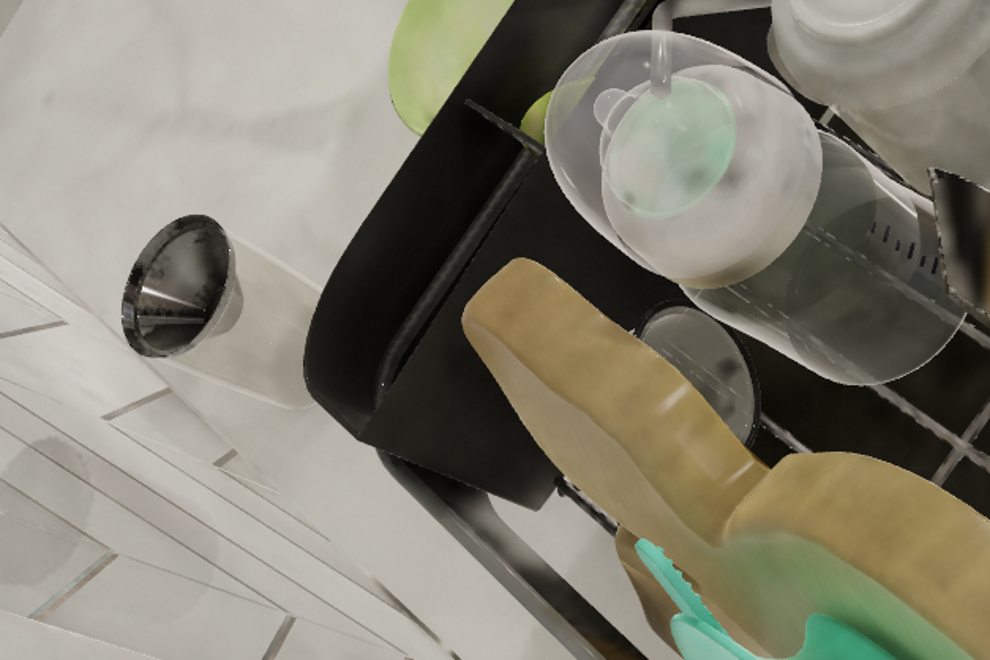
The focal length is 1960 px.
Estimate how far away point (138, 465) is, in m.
0.760
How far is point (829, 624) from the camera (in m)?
0.465
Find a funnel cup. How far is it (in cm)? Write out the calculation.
Position in the image: (201, 285)
Opposite edges: (145, 356), (213, 219)
Size in pixels = sqrt((213 - 145)**2 + (356 - 219)**2) = 153 px
Real size ~ 6.5 cm
Distance from the camera = focal length * real size / size in pixels = 1960 * 6.5 / 153 = 83.3 cm
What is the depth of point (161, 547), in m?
0.670
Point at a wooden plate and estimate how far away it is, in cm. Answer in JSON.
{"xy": [768, 577], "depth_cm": 49.0}
